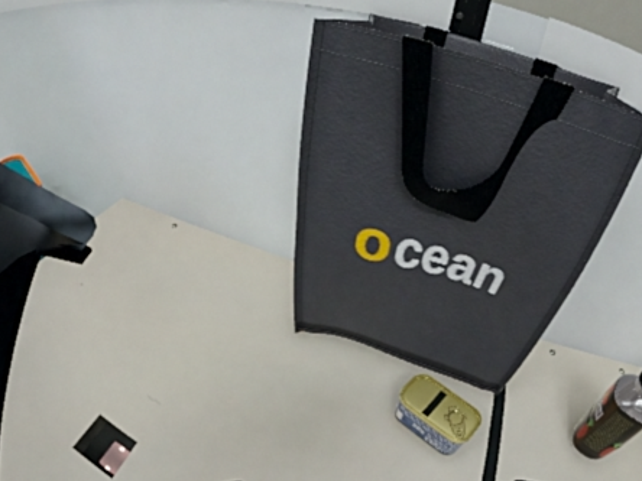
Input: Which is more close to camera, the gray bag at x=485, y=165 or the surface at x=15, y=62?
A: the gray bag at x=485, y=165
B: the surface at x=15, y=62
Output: A
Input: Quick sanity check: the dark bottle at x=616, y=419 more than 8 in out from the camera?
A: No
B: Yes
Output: B
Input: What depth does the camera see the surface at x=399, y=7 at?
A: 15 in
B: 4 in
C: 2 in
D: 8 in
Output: A
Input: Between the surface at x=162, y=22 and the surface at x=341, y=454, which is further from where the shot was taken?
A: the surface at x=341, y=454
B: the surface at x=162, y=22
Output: B
